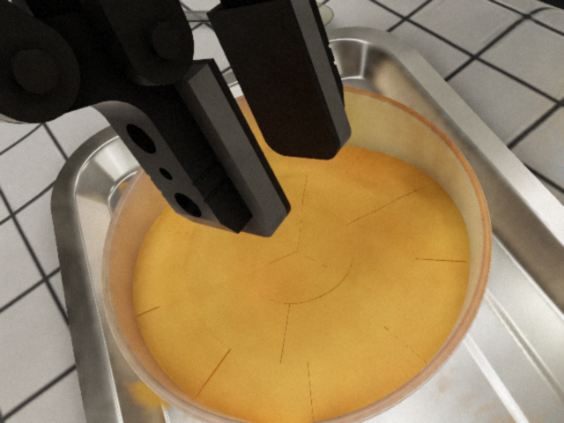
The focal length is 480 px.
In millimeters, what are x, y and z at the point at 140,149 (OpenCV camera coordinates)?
(-25, -11, 86)

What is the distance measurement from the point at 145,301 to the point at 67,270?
0.226ft

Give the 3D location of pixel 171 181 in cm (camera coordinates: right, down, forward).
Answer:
(-2.0, -0.5, 8.9)

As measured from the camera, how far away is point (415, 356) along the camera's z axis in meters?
0.127

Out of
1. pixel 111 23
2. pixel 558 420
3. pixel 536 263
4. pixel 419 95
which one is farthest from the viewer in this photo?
pixel 419 95

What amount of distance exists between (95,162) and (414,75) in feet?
0.516

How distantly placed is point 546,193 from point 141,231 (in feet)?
0.490

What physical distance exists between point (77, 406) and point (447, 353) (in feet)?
0.480

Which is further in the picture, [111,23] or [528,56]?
[528,56]

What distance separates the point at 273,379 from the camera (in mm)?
132

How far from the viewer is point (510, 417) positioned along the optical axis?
15.6 cm

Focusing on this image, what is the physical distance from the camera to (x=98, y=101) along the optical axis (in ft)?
0.226

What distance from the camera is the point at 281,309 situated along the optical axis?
0.483 ft

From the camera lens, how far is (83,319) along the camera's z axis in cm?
18.8

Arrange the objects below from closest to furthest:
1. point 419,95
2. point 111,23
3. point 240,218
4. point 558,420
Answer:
point 111,23 < point 240,218 < point 558,420 < point 419,95

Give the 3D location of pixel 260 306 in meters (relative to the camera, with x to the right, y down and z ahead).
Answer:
(-0.007, 0.029, 0.150)

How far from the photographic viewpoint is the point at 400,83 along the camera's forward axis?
227mm

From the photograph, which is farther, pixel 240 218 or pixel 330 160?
pixel 330 160

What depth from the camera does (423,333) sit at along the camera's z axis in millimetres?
131

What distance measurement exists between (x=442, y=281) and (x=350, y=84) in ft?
0.454

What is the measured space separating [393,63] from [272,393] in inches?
6.55

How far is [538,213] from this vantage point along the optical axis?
0.576ft

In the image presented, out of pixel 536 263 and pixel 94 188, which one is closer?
pixel 536 263
